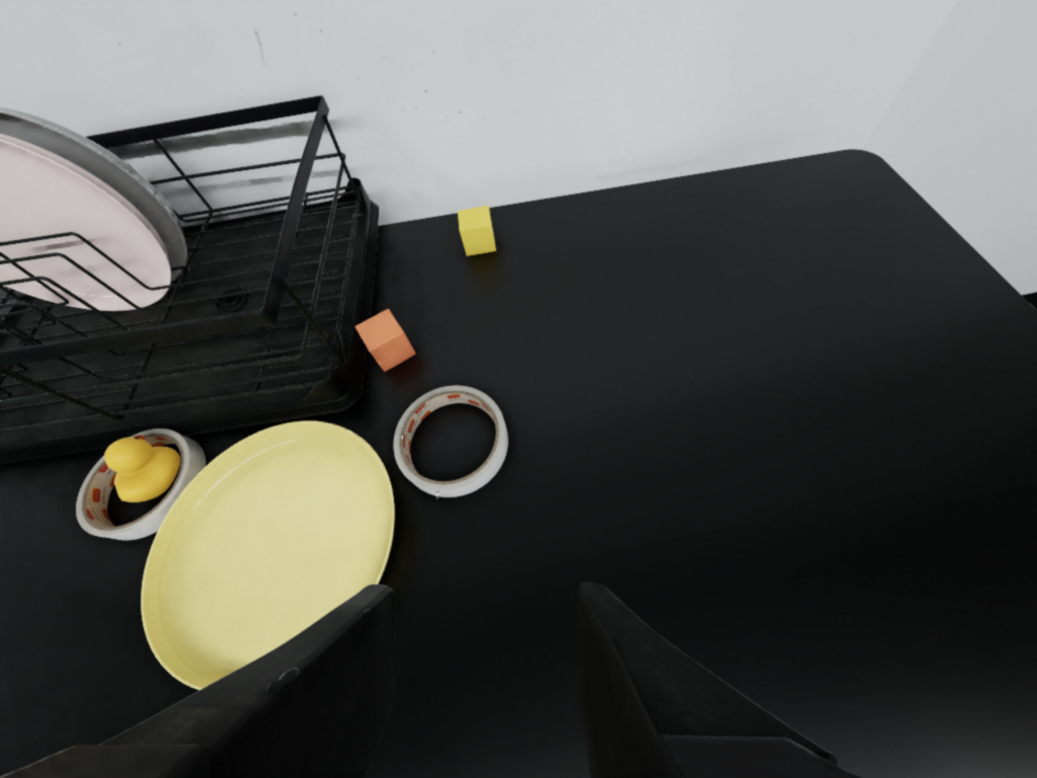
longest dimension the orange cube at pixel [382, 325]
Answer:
About 4.9cm.
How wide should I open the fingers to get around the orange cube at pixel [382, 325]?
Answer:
About 3.4cm.
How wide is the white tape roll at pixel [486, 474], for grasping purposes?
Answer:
About 9.1cm.
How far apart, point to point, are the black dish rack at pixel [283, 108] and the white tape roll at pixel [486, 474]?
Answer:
About 42.4cm.
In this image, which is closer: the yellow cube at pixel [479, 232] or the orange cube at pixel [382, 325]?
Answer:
The orange cube.
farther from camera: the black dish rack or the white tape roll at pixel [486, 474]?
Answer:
The black dish rack.
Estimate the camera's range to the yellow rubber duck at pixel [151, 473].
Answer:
About 32.2cm.
